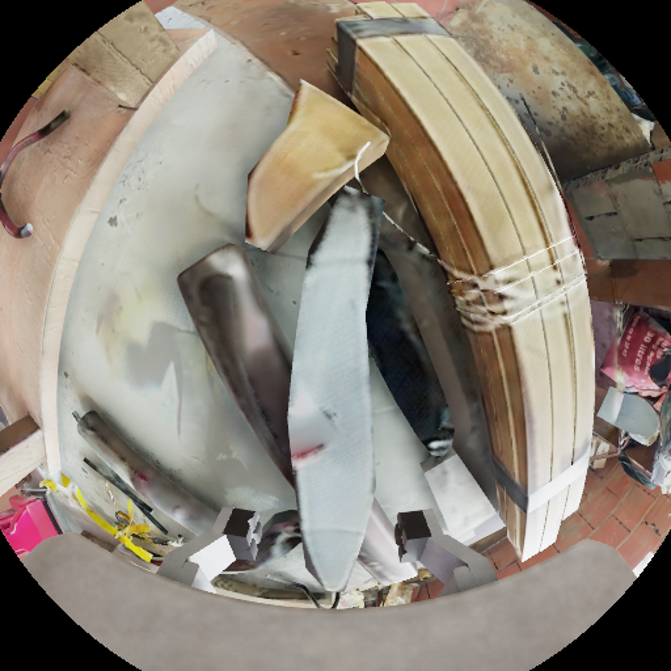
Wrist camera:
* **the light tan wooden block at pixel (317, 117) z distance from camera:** 87 mm
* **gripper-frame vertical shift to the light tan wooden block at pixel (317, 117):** up 171 mm
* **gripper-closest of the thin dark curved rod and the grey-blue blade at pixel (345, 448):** the grey-blue blade
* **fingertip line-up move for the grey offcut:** right 86 mm; down 45 mm
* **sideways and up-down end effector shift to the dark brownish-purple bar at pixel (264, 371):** left 24 mm; up 63 mm
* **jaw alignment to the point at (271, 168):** left 22 mm; up 145 mm
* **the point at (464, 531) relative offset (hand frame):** right 93 mm; down 64 mm; forward 31 mm
